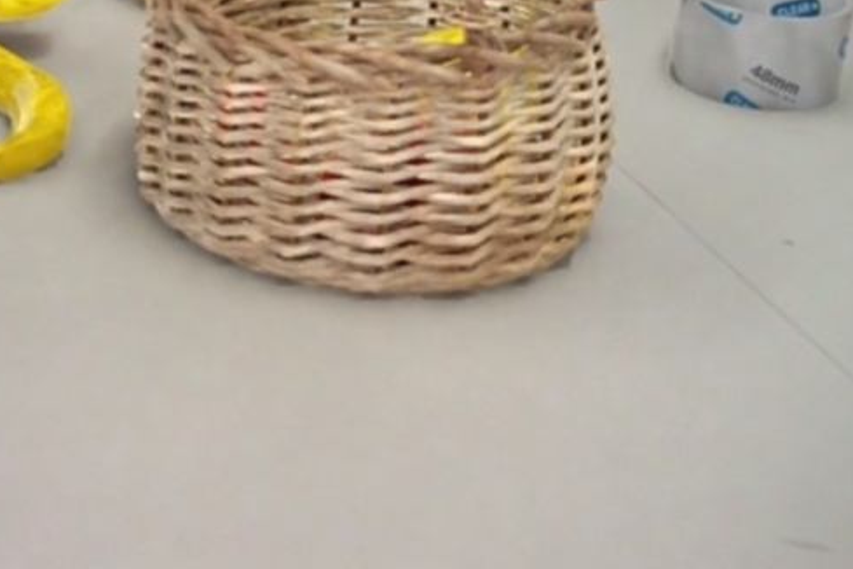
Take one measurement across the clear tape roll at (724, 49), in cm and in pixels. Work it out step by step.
True span ≈ 8.4 cm
Edge pixels: (675, 24), (845, 52)
Apparent span = √((845 - 675)² + (52 - 24)²) = 172 px
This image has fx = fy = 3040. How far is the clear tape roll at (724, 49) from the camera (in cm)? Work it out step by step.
Distance = focal length × true span / apparent span = 3040 × 8.4 / 172 = 148.5 cm
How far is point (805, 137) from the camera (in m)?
1.453
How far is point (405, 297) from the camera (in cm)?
123.1
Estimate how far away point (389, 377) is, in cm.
115.8
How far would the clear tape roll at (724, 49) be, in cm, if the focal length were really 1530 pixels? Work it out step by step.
Distance = focal length × true span / apparent span = 1530 × 8.4 / 172 = 74.7 cm
